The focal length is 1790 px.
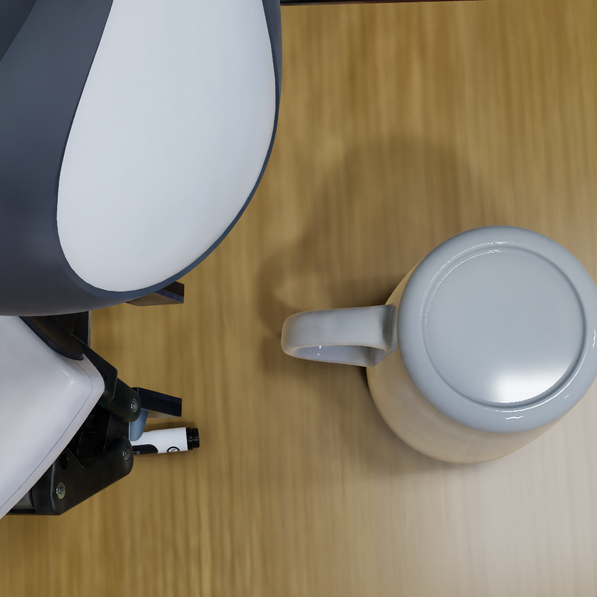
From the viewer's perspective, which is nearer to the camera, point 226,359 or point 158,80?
point 158,80

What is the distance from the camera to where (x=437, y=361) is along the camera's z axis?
687 millimetres

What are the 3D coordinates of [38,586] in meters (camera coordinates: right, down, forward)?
(-0.114, 0.126, 0.785)

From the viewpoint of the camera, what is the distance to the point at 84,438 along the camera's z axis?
25.62 inches

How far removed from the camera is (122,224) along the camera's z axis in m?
0.375

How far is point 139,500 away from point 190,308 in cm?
8.9

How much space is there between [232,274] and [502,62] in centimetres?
16.1

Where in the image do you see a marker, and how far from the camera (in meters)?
(160, 441), 0.786 meters

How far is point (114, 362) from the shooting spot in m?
0.803

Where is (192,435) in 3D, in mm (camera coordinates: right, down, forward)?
(-47, 61, 788)

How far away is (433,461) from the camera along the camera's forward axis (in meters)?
0.799

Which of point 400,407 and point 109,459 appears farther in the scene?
point 400,407

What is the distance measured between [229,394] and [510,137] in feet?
0.578

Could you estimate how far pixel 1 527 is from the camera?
789 millimetres

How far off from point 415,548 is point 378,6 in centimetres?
25.2

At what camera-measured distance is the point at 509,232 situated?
69.5cm

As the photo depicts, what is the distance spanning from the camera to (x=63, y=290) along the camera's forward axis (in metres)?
0.385

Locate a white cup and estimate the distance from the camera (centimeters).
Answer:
(517, 335), 69.0 centimeters

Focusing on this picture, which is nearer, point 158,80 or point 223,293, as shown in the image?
point 158,80
